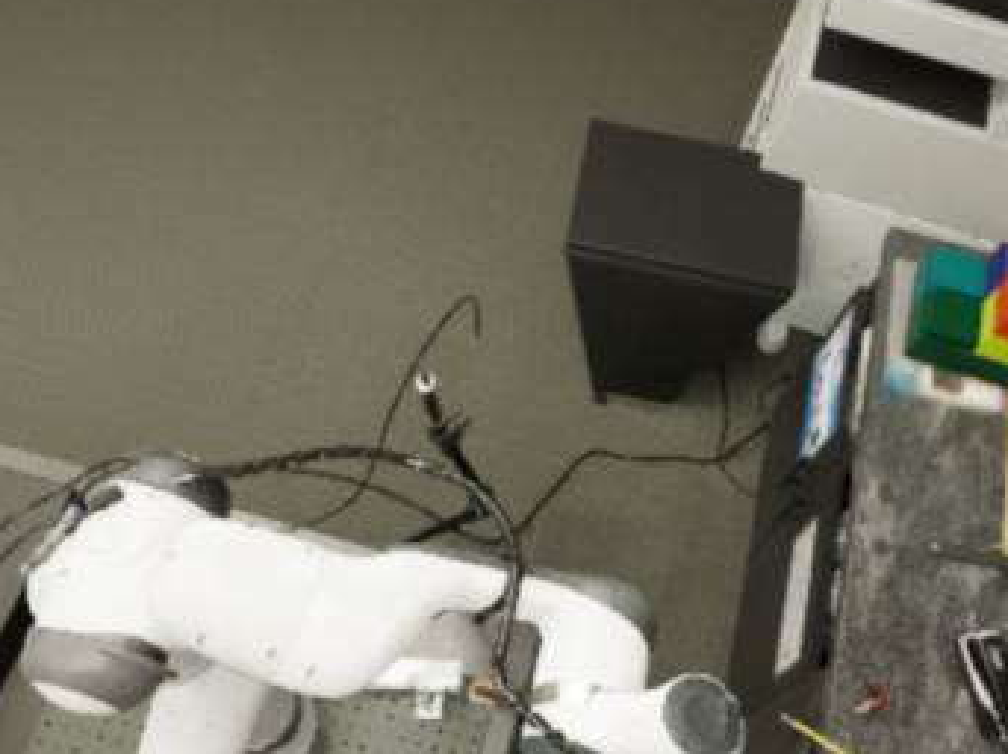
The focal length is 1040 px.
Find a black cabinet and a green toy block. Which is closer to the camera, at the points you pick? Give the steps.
Black cabinet: at (812, 419), depth ≈ 215.1 cm
Green toy block: at (947, 319), depth ≈ 173.1 cm
Compare the depths: 173.1 < 215.1
Closer to the camera: green toy block
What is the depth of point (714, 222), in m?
2.216
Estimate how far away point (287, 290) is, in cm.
269.6
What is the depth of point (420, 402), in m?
2.604
